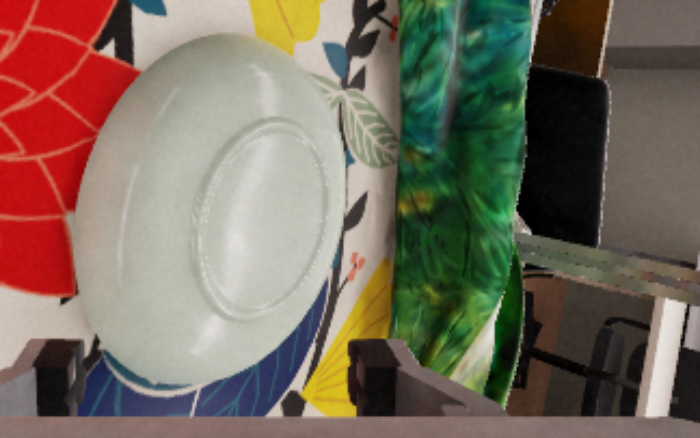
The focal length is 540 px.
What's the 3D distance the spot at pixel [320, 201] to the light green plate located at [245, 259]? 2.6 in
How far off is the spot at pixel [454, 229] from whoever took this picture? 17.9 in
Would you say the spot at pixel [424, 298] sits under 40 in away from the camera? yep
